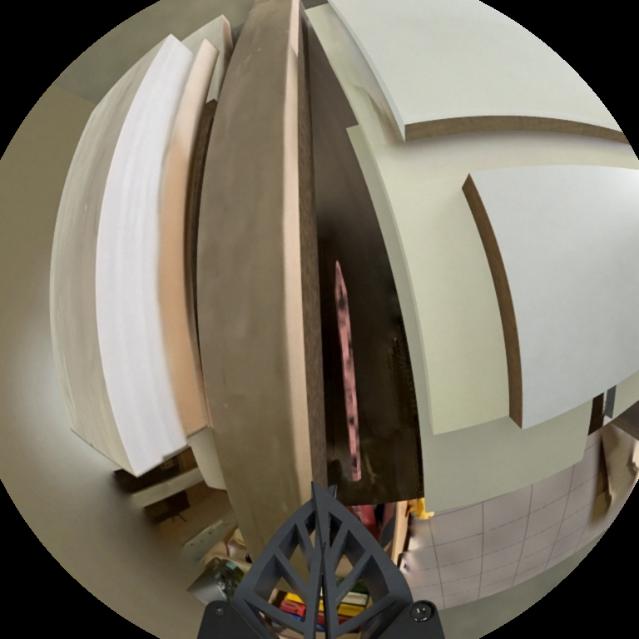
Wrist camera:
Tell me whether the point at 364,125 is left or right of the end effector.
That's right.
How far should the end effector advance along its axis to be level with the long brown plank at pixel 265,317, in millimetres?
Still 39 millimetres.
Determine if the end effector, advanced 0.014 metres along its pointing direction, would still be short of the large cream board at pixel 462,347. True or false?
True.
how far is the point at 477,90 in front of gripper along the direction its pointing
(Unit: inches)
1.3 inches more.
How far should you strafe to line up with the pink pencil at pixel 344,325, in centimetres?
Should be 1.3 centimetres to the right.
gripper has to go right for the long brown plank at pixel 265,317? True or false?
False.
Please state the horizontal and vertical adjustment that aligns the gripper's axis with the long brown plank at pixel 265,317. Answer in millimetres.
Go 26 millimetres to the left and 66 millimetres up.
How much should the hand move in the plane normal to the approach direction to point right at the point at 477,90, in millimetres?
The alignment correction needed for the point at 477,90 in the end effector's frame is 88 millimetres to the right and 200 millimetres up.
